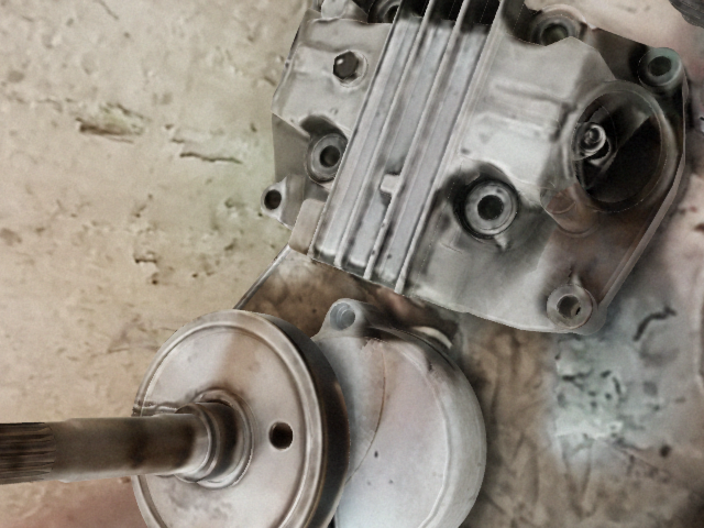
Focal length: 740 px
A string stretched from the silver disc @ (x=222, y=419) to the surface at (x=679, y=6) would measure 19.8 centimetres.
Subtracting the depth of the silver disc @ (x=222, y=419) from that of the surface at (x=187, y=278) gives 16.6 centimetres.
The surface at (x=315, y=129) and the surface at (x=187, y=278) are 18.0 centimetres apart.
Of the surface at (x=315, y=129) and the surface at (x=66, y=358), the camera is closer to the surface at (x=315, y=129).
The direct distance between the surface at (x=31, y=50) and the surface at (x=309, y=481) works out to 18.6 centimetres.
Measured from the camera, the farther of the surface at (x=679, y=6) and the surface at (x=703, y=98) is the surface at (x=703, y=98).
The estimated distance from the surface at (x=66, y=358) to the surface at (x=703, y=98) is 33.8 centimetres.
